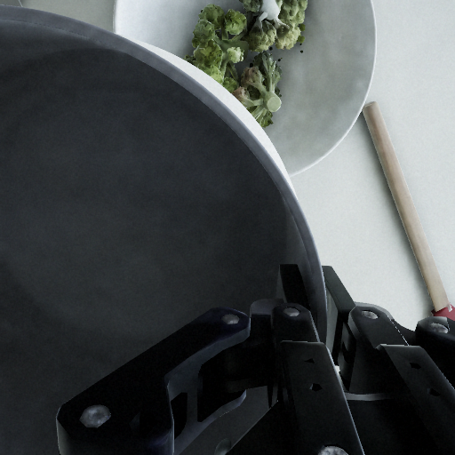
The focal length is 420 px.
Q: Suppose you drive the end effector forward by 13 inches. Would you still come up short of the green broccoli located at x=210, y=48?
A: Nope.
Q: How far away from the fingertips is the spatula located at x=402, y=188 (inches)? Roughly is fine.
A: 10
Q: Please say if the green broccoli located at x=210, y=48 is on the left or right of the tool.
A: left
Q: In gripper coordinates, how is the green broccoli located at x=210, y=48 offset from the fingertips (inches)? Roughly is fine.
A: left 2 / up 4 / forward 6
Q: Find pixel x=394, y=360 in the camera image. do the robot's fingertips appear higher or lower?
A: Higher.
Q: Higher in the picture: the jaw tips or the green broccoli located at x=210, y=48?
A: The green broccoli located at x=210, y=48.
